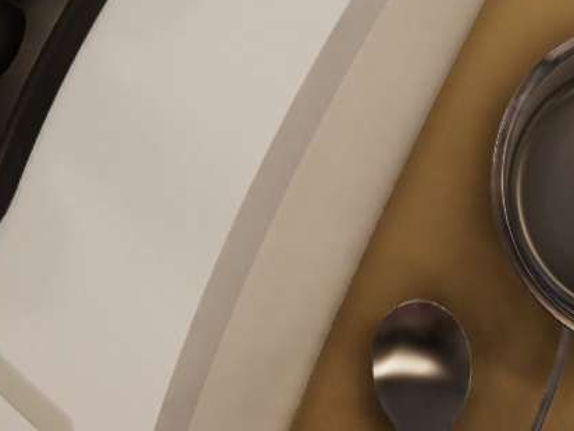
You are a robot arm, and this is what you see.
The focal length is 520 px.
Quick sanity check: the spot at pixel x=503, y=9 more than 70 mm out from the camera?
Yes.

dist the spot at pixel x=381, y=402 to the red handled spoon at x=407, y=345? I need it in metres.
0.020 m.

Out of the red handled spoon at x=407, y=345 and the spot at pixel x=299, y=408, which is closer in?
The red handled spoon at x=407, y=345.

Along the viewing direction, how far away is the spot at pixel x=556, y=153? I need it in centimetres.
14.5 cm.

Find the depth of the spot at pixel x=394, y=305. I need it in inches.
6.4 in.

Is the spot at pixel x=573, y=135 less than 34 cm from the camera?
Yes.

